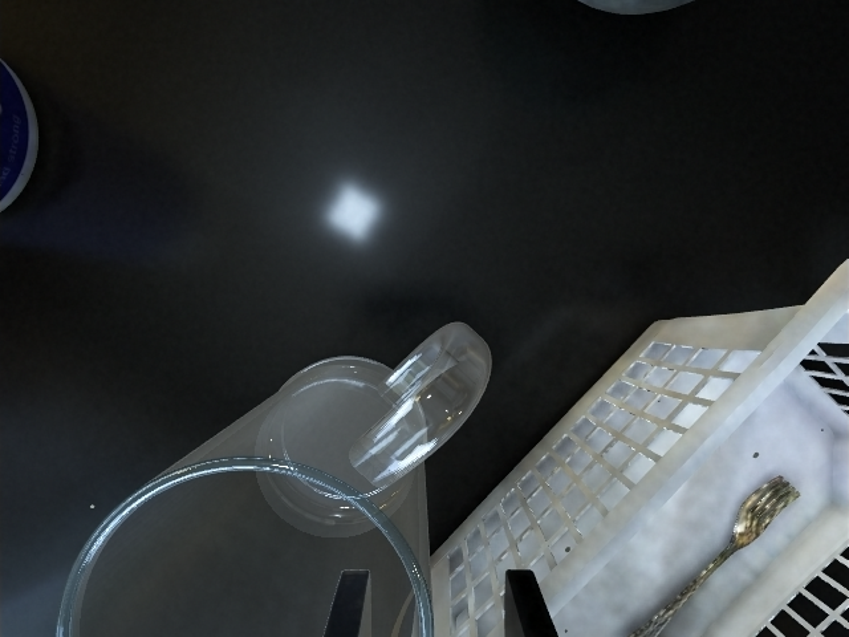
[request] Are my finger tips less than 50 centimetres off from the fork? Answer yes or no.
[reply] yes
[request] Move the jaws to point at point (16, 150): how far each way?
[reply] 22 centimetres left; 16 centimetres up
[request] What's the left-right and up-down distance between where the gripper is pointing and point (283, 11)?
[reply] 8 centimetres left; 24 centimetres up
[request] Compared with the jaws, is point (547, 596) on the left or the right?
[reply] right
